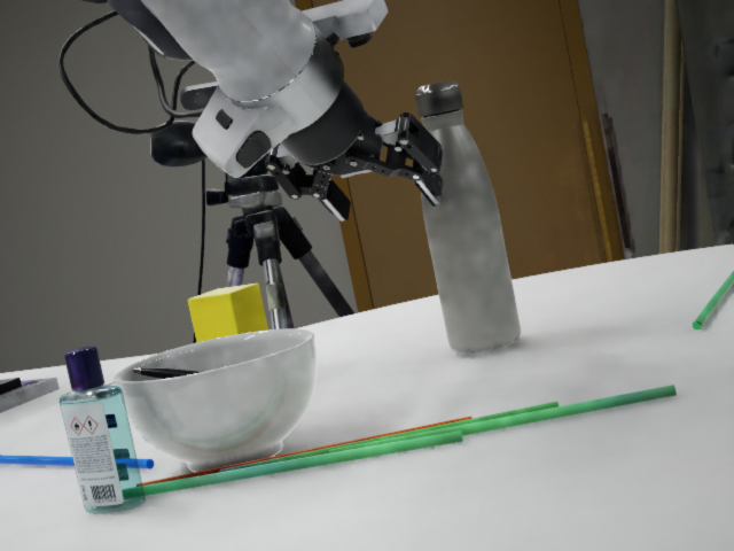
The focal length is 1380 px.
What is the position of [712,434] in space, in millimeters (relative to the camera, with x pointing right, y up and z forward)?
(214, -98, 852)

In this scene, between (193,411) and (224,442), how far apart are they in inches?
1.36

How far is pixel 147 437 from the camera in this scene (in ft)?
3.318

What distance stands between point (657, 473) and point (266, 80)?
43.4 cm

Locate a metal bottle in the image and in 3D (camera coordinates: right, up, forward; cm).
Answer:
(468, 217), at (9.3, 5.3, 126.3)

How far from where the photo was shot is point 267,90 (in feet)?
3.433

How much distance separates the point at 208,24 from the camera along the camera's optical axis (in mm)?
990

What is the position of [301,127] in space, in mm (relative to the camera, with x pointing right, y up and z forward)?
(-52, 116, 1081)

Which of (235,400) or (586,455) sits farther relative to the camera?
(235,400)

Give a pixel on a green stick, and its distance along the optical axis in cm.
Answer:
[489, 427], 97.4 cm

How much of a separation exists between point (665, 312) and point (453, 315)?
0.662 feet

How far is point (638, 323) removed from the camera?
127.6 centimetres

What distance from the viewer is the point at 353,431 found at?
106.5 centimetres

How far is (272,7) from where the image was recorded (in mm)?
1011

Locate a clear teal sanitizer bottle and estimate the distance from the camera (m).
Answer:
(116, 465), 0.952 m

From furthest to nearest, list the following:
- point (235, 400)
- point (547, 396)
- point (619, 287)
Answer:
point (619, 287) > point (547, 396) > point (235, 400)

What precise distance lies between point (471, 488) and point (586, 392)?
225 millimetres

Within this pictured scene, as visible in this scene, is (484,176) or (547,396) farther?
(484,176)

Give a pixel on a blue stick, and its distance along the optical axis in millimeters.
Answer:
(48, 460), 1163 millimeters

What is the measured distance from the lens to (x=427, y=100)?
1.268 m

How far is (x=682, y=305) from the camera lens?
51.88 inches
